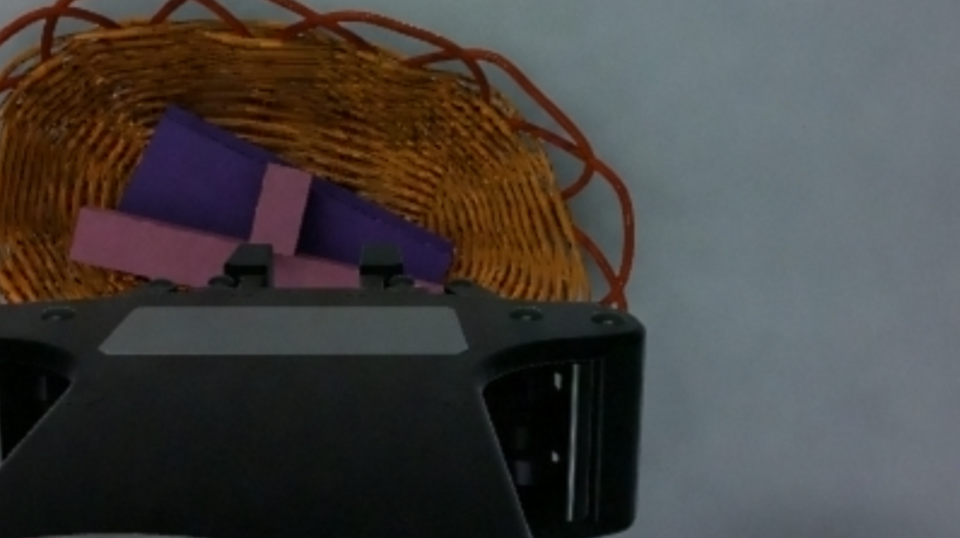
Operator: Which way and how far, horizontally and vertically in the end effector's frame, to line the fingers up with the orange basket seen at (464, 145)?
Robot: right 37 mm, up 22 mm
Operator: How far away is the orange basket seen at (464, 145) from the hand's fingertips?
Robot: around 86 mm
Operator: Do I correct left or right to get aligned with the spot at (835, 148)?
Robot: right
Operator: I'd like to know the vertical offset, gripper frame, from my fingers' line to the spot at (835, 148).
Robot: up 19 mm
